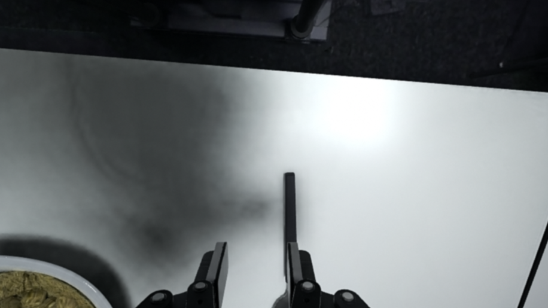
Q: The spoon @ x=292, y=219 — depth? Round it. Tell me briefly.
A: The distance between the lens and the spoon @ x=292, y=219 is 26 centimeters.
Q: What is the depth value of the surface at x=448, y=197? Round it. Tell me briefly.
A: The distance from the camera to the surface at x=448, y=197 is 27 centimeters.
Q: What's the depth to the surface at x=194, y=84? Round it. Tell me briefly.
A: From where the picture was taken, the surface at x=194, y=84 is about 24 centimeters away.
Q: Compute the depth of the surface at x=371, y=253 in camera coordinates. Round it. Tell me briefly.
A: The distance from the camera to the surface at x=371, y=253 is 28 centimeters.
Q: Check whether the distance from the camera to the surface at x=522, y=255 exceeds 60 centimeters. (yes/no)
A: No.
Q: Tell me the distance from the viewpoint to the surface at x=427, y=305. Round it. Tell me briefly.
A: The z-distance from the camera to the surface at x=427, y=305 is 30 centimeters.
